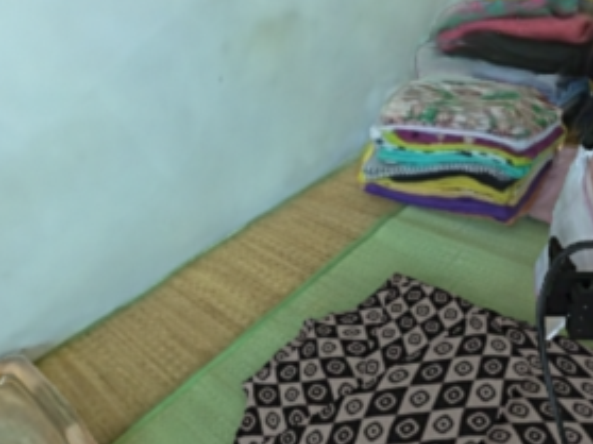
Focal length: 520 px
[request] From this vantage point, how far off is the spot at pixel (x=506, y=45)?
[reply] 132.4 cm
[request] The spot at pixel (x=574, y=364) and the spot at pixel (x=551, y=32): which is further from the camera?
[reply] the spot at pixel (x=551, y=32)
[request] Check whether the distance from the camera to the spot at pixel (x=66, y=406) is below 140 cm. Return a boolean.
[reply] true
[request] distance camera the spot at pixel (x=466, y=145)
[reply] 105.5 cm
[request] What's the range from the camera to the spot at pixel (x=360, y=357)?
[reply] 82.5 cm
[request] How far is the spot at pixel (x=404, y=94) from me, looking through this camera?
[reply] 115.4 cm
